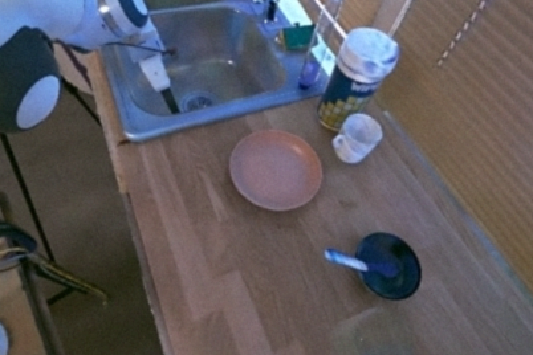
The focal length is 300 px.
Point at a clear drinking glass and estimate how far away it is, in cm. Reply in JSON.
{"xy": [386, 331], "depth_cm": 45.2}
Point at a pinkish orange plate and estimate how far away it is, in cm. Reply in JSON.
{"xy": [295, 176], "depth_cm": 65.9}
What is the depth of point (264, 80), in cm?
92.3
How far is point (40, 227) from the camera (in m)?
1.239
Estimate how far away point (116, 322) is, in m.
1.354
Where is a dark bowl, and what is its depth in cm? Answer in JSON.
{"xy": [403, 289], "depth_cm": 54.9}
